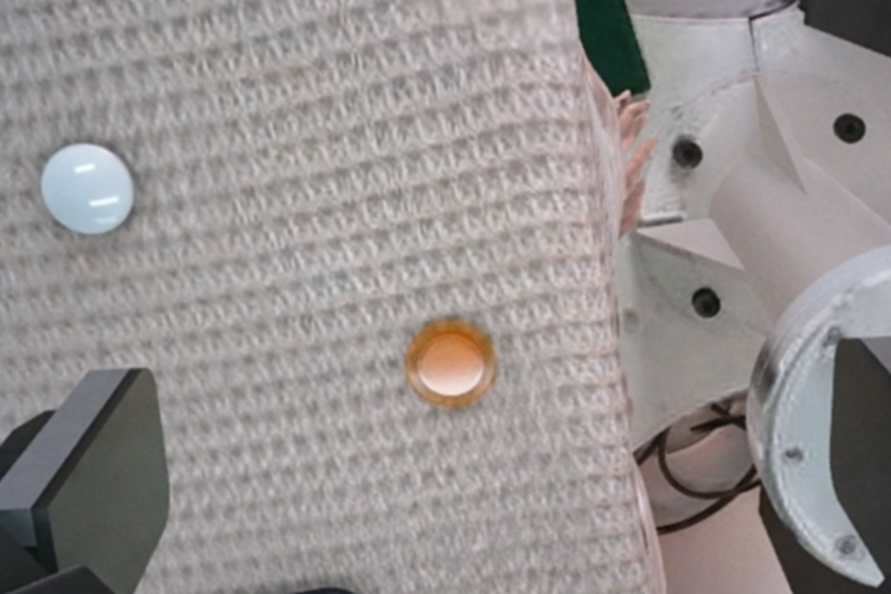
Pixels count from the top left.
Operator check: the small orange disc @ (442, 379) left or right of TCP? left
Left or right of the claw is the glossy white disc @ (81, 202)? left
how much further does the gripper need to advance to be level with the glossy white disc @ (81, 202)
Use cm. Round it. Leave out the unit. 21
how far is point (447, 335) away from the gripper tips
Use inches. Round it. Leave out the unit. 9
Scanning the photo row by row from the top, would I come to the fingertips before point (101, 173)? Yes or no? no
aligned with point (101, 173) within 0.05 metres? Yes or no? no
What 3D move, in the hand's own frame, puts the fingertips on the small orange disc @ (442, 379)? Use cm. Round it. left by 1, down by 9 and forward by 21
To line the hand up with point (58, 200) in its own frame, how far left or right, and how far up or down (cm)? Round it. left by 13 and down by 3
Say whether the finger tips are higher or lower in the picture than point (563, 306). lower
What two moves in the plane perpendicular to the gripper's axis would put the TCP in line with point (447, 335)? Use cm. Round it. left by 1 and down by 7
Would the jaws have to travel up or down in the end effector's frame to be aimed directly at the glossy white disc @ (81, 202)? down
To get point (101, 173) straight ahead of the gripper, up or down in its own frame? down
